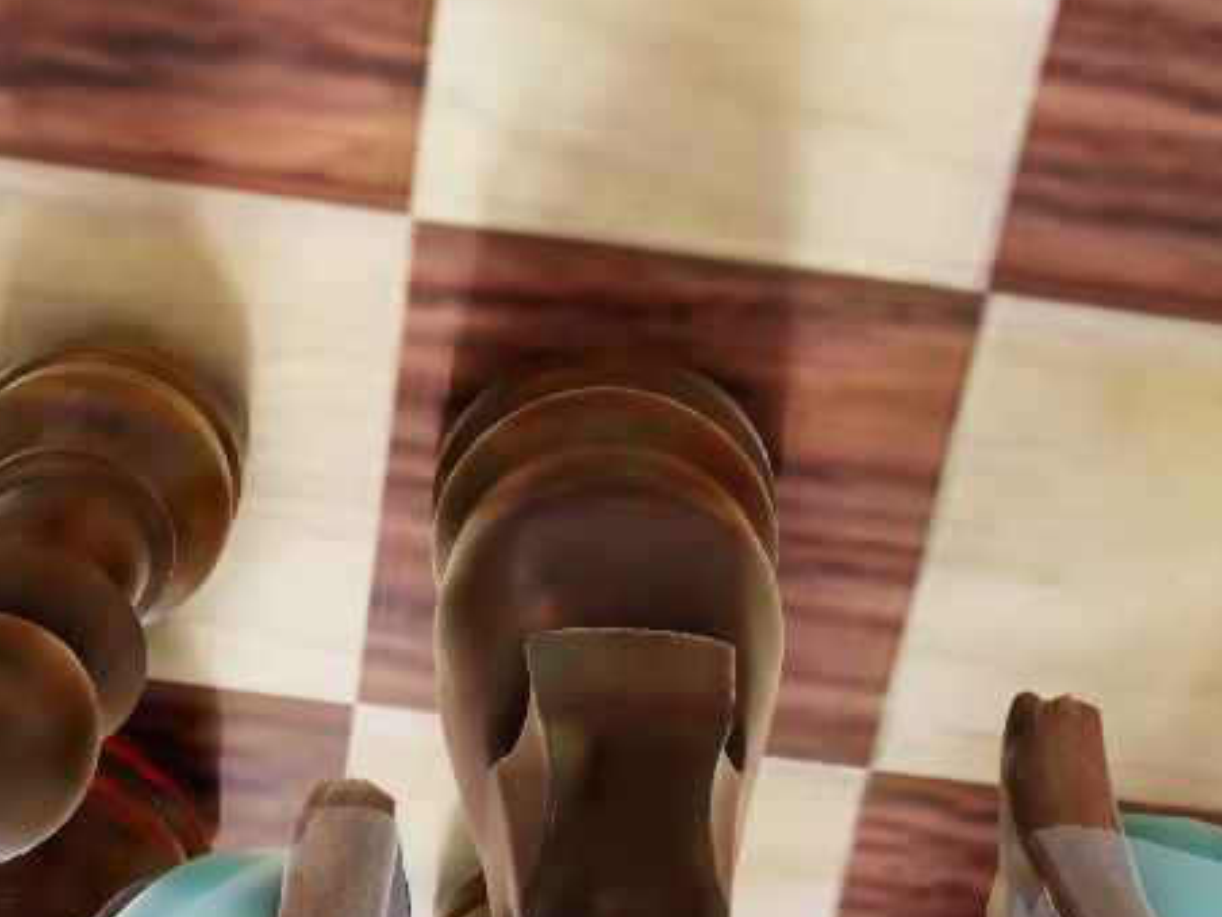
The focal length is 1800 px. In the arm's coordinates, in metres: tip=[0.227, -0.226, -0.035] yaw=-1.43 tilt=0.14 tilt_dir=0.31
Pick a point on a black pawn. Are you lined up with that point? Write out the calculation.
Black pawn: pixel (50, 466)
Where the gripper would land: (771, 611)
Error right in the image ≈ -0.035 m
Error up in the image ≈ 0.005 m
Image right, in the arm's axes = (cos(yaw), sin(yaw)) = (cos(-1.43), sin(-1.43)) = (0.140, -0.990)
Image up, in the arm's axes = (-sin(yaw), cos(yaw)) = (0.990, 0.140)
Move = error right × image right + error up × image up = -0.035 × (0.140, -0.990) + 0.005 × (0.990, 0.140) = (0.000, 0.035) m
Target = tip + move = (0.227, -0.226) + (0.000, 0.035) = (0.227, -0.191) m
Distance to move = √(0.000² + 0.035²) = 0.035 m
Lined up (within 0.02 m)? 0.035 ≥ 0.02, so no
